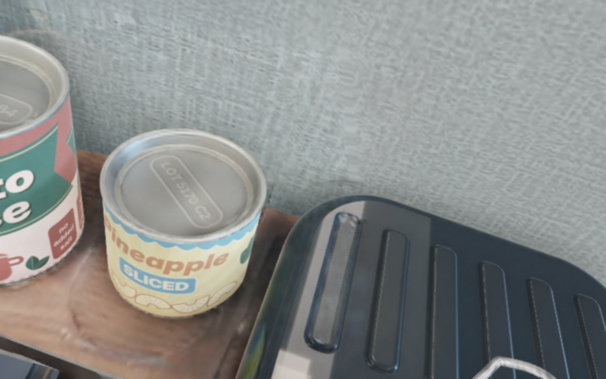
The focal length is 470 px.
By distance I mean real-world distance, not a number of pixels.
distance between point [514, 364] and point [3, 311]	8 inches.
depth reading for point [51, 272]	8 inches.
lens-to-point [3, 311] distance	8 inches.
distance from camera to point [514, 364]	5 inches.
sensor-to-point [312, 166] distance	10 inches.
